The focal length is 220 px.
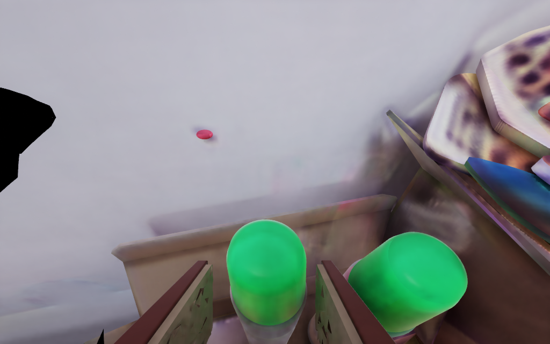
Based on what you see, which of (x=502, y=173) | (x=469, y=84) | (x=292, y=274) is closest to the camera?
(x=292, y=274)

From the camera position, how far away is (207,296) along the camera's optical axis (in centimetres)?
7.0

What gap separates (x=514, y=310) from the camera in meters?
0.096

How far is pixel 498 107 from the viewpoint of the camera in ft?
0.278

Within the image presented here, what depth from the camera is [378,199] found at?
14.3 cm

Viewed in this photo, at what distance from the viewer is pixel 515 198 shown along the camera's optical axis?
0.074 metres

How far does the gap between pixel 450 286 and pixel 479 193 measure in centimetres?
4.7

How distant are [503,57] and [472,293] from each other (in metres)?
0.110

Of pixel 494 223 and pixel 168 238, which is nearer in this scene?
pixel 494 223

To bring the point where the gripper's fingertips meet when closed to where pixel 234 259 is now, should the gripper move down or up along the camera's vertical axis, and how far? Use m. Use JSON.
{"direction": "up", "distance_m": 0.020}

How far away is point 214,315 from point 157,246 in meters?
0.077

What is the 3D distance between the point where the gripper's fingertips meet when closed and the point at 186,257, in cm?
8.0

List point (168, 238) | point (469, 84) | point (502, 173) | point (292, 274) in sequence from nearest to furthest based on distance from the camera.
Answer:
point (292, 274)
point (502, 173)
point (469, 84)
point (168, 238)

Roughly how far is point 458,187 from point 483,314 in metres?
0.066

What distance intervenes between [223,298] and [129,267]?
60mm

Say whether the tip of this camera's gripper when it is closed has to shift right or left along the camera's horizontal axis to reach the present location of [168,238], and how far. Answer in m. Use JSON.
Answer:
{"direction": "left", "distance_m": 0.055}

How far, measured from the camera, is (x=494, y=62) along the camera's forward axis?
0.294 ft

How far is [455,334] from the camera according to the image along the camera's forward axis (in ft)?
0.418

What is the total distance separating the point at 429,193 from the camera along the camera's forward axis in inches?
4.87

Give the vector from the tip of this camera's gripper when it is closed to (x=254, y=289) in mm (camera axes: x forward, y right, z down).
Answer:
(-21, -1, -13)

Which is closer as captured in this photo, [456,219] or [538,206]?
[538,206]

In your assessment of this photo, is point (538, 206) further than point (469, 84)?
No

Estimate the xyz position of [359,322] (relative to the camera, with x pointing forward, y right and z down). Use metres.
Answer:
(0.046, 0.017, 0.031)

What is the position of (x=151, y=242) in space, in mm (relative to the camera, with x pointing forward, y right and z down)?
(122, -67, 38)

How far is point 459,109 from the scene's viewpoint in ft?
0.314

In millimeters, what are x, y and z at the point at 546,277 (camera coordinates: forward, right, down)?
(83, 100, 39)
